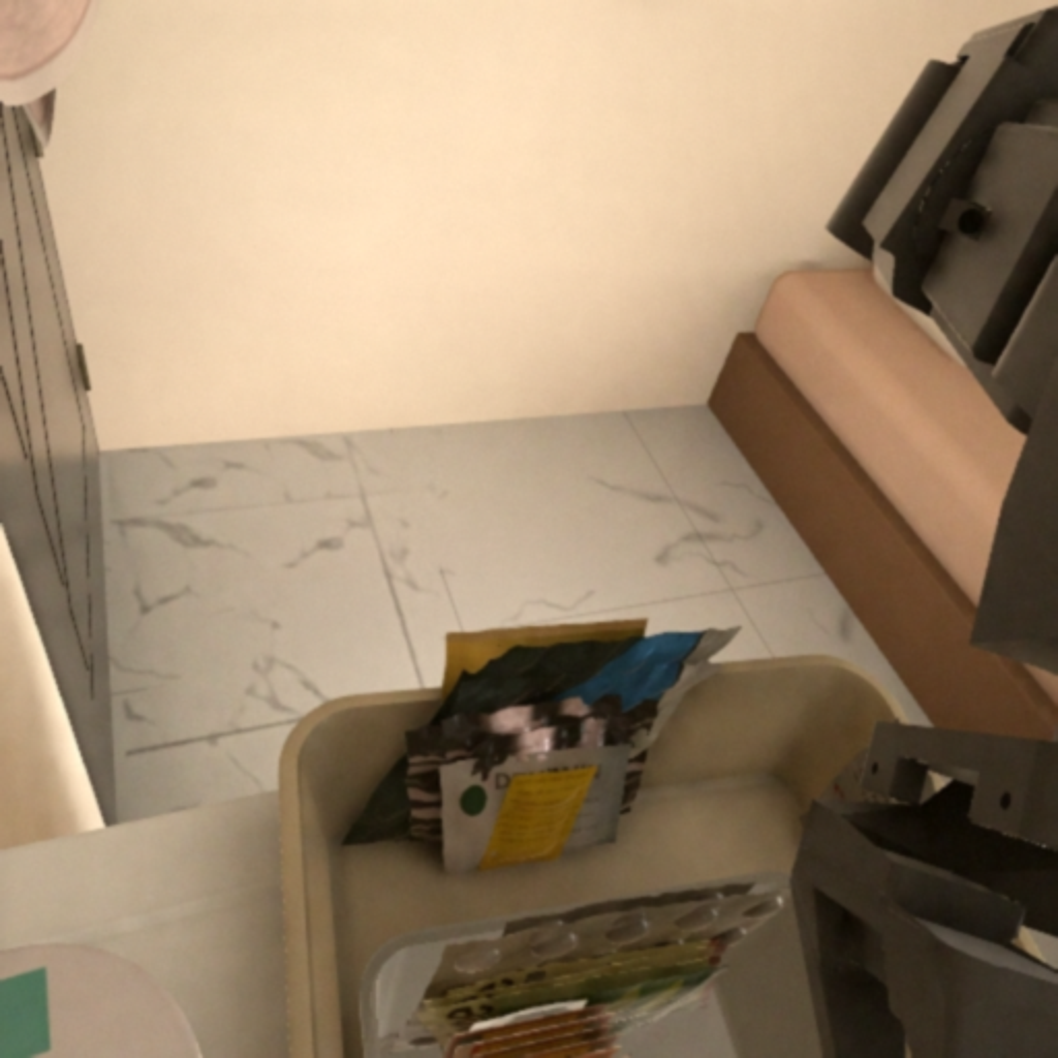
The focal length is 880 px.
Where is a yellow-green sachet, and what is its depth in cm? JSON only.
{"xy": [556, 972], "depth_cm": 26.5}
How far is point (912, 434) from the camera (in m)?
1.741
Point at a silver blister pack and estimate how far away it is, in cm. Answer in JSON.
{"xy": [744, 910], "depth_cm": 26.5}
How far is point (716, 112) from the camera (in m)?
1.738
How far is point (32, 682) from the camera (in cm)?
76.9
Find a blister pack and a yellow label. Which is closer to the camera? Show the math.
Blister pack: pixel (532, 920), depth ≈ 24.1 cm
Yellow label: pixel (532, 833), depth ≈ 34.2 cm
Compare the depths: 24.1 < 34.2
Closer to the camera: blister pack
